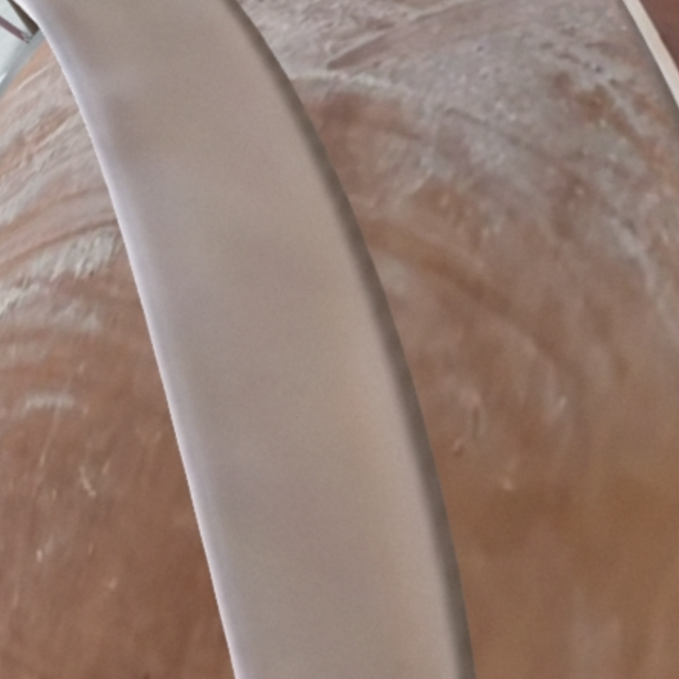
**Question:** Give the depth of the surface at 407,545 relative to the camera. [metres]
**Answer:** 0.074 m

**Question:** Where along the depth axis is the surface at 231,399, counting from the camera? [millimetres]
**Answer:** 80 mm

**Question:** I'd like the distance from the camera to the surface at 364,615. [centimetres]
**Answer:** 7.2 cm

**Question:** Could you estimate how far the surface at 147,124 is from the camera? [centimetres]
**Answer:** 9.3 cm

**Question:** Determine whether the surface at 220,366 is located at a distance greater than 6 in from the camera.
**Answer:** no

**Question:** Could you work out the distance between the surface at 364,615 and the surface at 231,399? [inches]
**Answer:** 1.4 in

